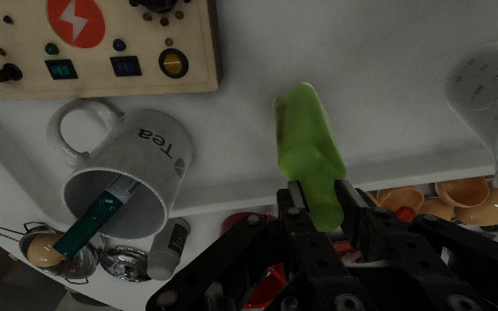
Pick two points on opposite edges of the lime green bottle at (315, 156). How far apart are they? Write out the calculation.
True span: about 3.8 cm
Endpoints: (280, 169), (338, 149)
Span in the image = sqrt((338 - 280)^2 + (169 - 149)^2) = 61 px
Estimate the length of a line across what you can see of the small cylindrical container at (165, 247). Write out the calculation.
True span: about 3.9 cm
Endpoints: (152, 243), (181, 253)
Span in the image = sqrt((181 - 152)^2 + (253 - 243)^2) = 31 px
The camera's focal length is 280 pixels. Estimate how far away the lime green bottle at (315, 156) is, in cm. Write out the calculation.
Depth = focal length * true span / span in the image = 280 * 3.8 / 61 = 17.4 cm
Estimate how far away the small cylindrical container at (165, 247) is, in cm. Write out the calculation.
Depth = focal length * true span / span in the image = 280 * 3.9 / 31 = 35.2 cm
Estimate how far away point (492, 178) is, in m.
0.308
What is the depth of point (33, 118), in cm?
28.4
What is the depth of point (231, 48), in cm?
23.6
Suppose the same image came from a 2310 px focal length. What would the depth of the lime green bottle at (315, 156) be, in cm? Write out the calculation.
Depth = focal length * true span / span in the image = 2310 * 3.8 / 61 = 143.9 cm
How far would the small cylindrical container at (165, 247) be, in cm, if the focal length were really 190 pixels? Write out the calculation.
Depth = focal length * true span / span in the image = 190 * 3.9 / 31 = 23.9 cm
